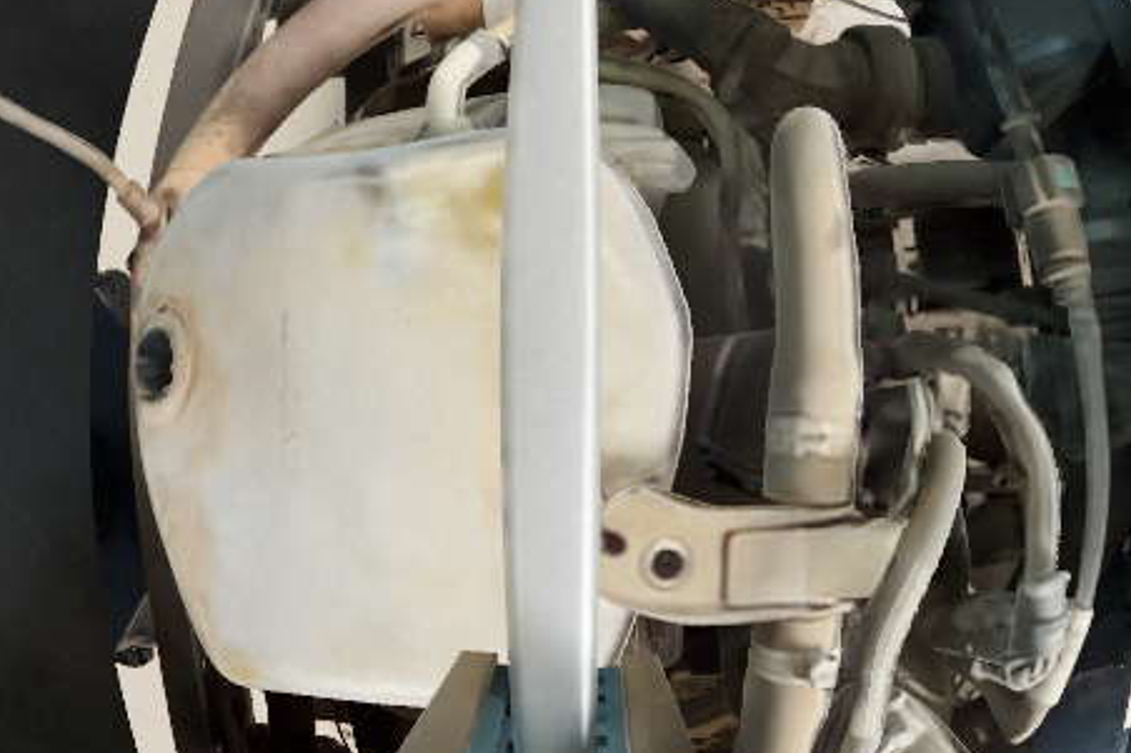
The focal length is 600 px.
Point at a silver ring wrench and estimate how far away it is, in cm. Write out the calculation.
Location: (536, 539)
Opposite edges: (500, 347), (599, 348)
Size in the image = √((599 − 500)² + (348 − 347)²) = 99 px
Real size ≈ 1.0 cm
Depth = focal length × real size ÷ size in the image = 600 × 1.0 ÷ 99 = 6.1 cm
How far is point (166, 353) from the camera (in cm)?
15.0
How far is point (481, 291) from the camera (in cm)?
13.4
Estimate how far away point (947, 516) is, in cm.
10.8
